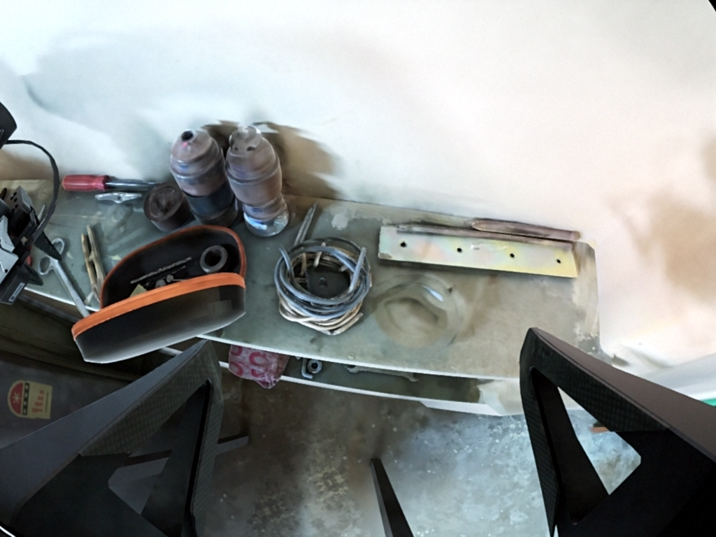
**i need the depth for the brownish rounded cylinder seen at [254, 187]
I need it in centimetres. Answer in a sentence.**
From where the picture was taken, the brownish rounded cylinder seen at [254, 187] is about 30.2 cm away.

**Which lies at a shorter distance from the camera: the red handled screwdriver seen at [94, 182] or the coiled cable seen at [284, 263]? Answer in a sentence.**
Out of the red handled screwdriver seen at [94, 182] and the coiled cable seen at [284, 263], closest to the camera is the coiled cable.

**Straight-line distance, the brownish ribbed cylinder seen at [189, 166] to the brownish rounded cylinder seen at [254, 187]? I need it in centimetres. Answer in a sentence.**
A straight line from the brownish ribbed cylinder seen at [189, 166] to the brownish rounded cylinder seen at [254, 187] would be 6.6 cm long.

**depth of the spot at [675, 35]
I need it in centimetres. Tell me briefly.**
The depth at the spot at [675, 35] is 12.9 cm.

**Could you check if the long narrow bar seen at [551, 244] is closer to the camera than 20 cm? Return a boolean.**
false

**Report the point-to-point distance between the round brown cap seen at [166, 199] and the red handled screwdriver seen at [94, 182]. I need it in centimetres. Answer in a sentence.**
The 3D distance between the round brown cap seen at [166, 199] and the red handled screwdriver seen at [94, 182] comes to 15.0 cm.

**Find the depth of the round brown cap seen at [166, 199]. I need it in centimetres. Answer in a sentence.**
From the lens, the round brown cap seen at [166, 199] is about 37.1 cm away.

**Work out which of the brownish ribbed cylinder seen at [189, 166] and the metal plate seen at [524, 259] is closer to the camera. Answer in a sentence.**
Of the brownish ribbed cylinder seen at [189, 166] and the metal plate seen at [524, 259], nearest the camera position is the brownish ribbed cylinder.

